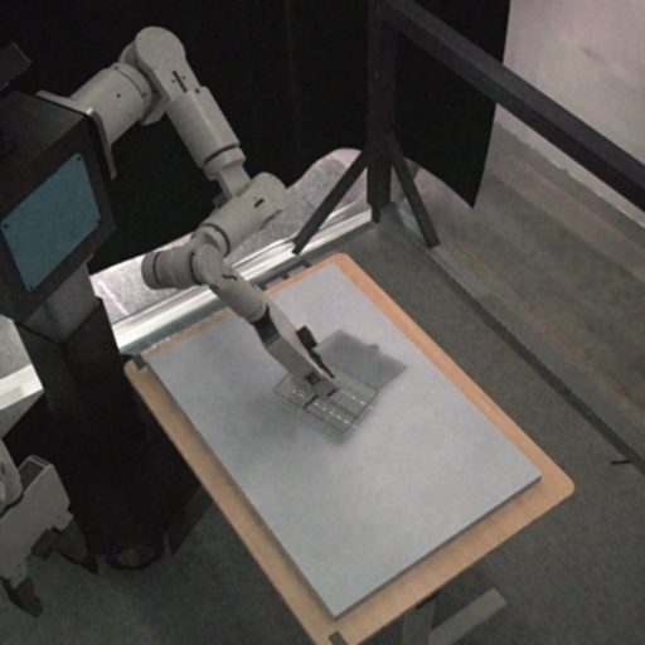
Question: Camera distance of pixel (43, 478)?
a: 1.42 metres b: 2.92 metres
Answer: a

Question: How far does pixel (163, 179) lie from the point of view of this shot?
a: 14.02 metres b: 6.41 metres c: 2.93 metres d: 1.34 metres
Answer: c

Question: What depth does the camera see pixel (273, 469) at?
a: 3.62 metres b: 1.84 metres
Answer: b

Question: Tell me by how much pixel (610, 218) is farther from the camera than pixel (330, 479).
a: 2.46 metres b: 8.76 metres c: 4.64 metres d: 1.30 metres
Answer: d

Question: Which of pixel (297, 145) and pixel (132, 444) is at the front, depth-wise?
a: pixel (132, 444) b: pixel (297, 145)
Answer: a

